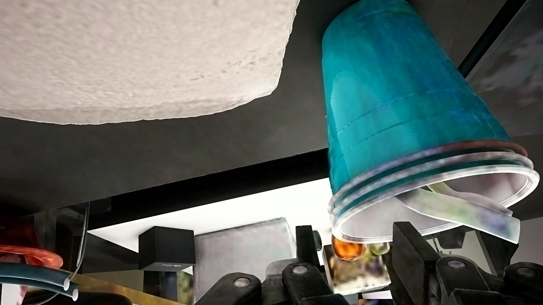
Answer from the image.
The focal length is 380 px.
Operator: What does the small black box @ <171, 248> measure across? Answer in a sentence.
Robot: My estimate is 4.4 inches.
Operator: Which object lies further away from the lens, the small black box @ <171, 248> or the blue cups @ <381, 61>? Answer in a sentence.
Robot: The small black box sits farther back.
